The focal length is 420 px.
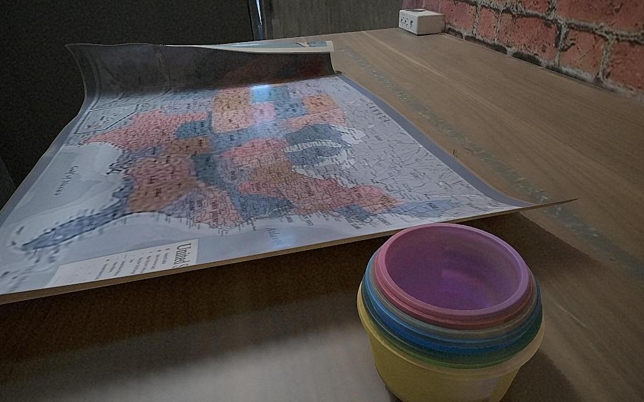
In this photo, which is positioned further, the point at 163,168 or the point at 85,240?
the point at 163,168

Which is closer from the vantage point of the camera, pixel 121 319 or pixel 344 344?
pixel 344 344

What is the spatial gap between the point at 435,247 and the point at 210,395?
14.1 cm

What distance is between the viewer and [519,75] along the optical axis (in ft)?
2.265

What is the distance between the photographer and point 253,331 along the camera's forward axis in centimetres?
25.3

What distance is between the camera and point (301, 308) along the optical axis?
266 millimetres

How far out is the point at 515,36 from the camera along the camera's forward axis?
0.787 m

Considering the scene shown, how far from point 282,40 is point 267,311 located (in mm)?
985

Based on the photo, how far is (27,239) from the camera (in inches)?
13.84

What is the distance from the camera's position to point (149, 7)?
201.5cm

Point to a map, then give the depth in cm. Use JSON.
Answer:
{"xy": [311, 157], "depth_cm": 46.0}

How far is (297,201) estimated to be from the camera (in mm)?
376

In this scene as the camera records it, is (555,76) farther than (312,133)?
Yes

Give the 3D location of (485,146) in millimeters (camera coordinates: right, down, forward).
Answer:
(179, -60, 460)

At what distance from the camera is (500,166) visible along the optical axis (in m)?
0.417

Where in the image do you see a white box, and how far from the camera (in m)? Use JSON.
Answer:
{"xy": [424, 27], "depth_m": 1.037}

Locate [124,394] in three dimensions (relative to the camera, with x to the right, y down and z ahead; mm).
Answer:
(-104, 102, 221)

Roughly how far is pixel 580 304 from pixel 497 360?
12.0 cm

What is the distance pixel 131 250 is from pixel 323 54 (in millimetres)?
576

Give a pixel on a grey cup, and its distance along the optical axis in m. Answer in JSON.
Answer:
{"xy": [412, 323], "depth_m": 0.175}
